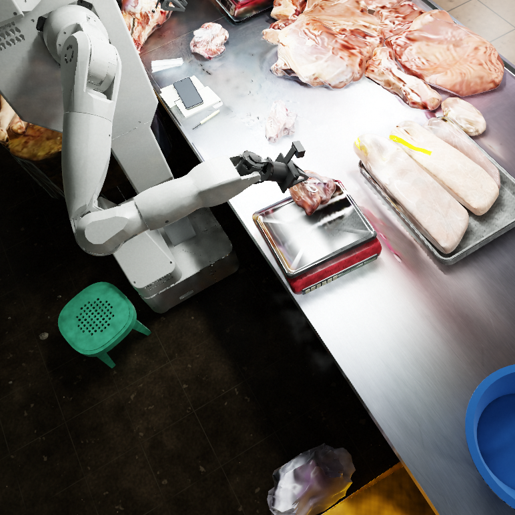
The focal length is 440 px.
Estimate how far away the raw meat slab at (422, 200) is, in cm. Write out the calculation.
True size ~ 46.5 cm
Edge pixels: (358, 136), (461, 239)
Apparent size = sqrt((461 - 358)**2 + (239 - 136)**2) = 146 px
Distance from the camera = focal length * true size / apparent size = 440 * 46.5 / 146 = 140.1 cm
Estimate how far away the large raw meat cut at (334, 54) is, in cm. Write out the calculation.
True size ~ 35.4 cm
Edge pixels: (278, 44), (367, 61)
Apparent size = sqrt((367 - 278)**2 + (61 - 44)**2) = 91 px
Distance from the camera = focal length * true size / apparent size = 440 * 35.4 / 91 = 171.2 cm
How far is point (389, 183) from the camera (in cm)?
142.9
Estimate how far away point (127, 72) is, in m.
1.320
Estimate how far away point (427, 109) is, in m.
1.678
